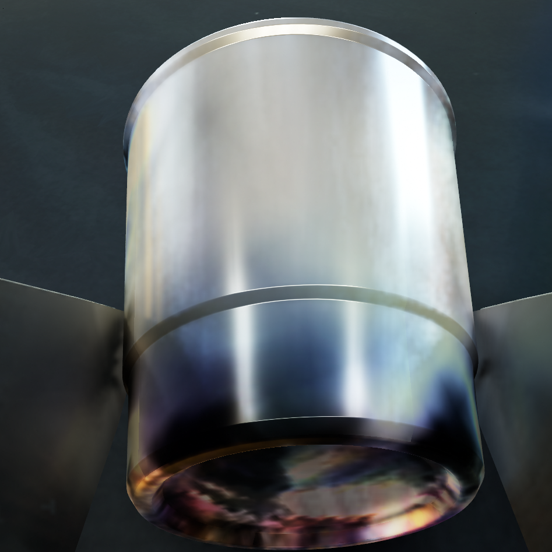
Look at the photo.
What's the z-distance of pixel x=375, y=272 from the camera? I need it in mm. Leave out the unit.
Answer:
88
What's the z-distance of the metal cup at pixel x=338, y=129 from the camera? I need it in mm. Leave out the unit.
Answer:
101
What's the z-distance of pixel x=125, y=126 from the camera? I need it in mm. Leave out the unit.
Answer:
129
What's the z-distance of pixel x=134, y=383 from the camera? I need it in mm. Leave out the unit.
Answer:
95
